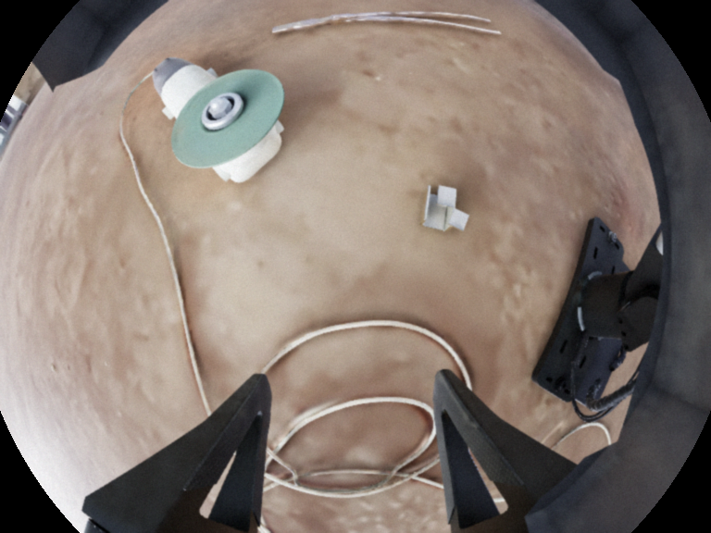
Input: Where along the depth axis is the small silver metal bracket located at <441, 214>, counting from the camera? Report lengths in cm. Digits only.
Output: 22.3
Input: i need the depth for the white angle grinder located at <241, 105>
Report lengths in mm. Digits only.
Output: 145
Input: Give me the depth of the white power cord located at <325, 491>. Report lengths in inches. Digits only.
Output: 7.0
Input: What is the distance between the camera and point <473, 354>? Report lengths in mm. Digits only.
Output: 211
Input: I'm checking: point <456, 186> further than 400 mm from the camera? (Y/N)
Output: N
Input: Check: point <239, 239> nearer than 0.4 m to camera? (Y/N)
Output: Y
